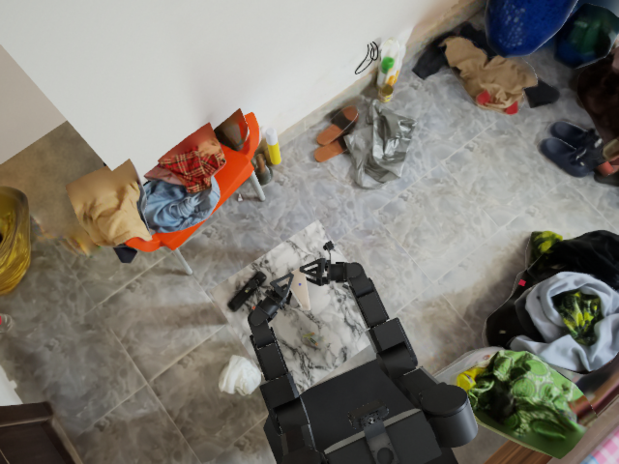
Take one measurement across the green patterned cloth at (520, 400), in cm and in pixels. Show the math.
Actual size ≈ 30.3 cm
Edge pixels: (498, 433), (547, 363)
Apparent size = sqrt((547 - 498)^2 + (433 - 363)^2) = 85 px
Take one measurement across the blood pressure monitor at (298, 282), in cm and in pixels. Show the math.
Actual size ≈ 13.2 cm
Edge pixels: (296, 268), (302, 309)
Apparent size = sqrt((302 - 296)^2 + (309 - 268)^2) = 41 px
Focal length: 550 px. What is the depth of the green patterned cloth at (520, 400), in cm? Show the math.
Distance = focal length * actual size / apparent size = 550 * 30.3 / 85 = 196.1 cm
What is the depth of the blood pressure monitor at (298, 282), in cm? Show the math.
Distance = focal length * actual size / apparent size = 550 * 13.2 / 41 = 177.1 cm
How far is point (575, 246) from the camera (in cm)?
222.1
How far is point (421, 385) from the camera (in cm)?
150.1
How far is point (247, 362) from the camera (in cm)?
221.6
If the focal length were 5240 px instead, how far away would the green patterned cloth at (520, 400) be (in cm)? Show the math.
Distance = focal length * actual size / apparent size = 5240 * 30.3 / 85 = 1867.9 cm
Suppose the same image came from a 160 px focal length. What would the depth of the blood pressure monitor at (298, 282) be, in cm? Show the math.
Distance = focal length * actual size / apparent size = 160 * 13.2 / 41 = 51.5 cm
